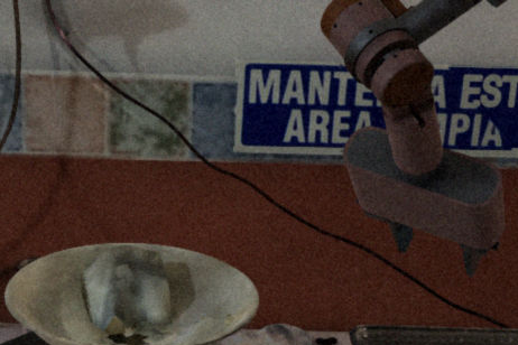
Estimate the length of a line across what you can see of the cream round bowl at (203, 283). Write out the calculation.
Physical size ≈ 20.1 cm
Edges: (6, 304), (259, 304)
Apparent size = 259 - 6 = 253 px
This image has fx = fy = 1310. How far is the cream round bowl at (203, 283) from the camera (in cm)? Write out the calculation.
Distance from the camera = focal length * physical size / apparent size = 1310 * 20.1 / 253 = 104.1 cm
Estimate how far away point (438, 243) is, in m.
1.698
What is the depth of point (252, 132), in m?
1.605
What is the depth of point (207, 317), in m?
1.109
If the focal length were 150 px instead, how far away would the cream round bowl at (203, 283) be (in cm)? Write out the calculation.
Distance from the camera = focal length * physical size / apparent size = 150 * 20.1 / 253 = 11.9 cm
